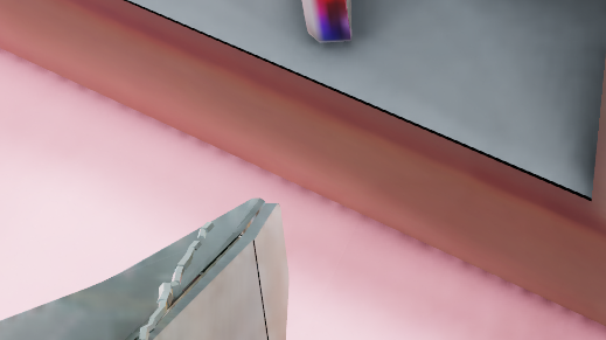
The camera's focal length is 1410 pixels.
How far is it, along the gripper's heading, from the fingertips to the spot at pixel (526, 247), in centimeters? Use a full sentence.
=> The axial distance from the jaws to the spot at pixel (526, 247) is 6.0 centimeters.
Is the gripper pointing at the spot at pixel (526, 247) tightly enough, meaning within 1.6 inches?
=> Nope.
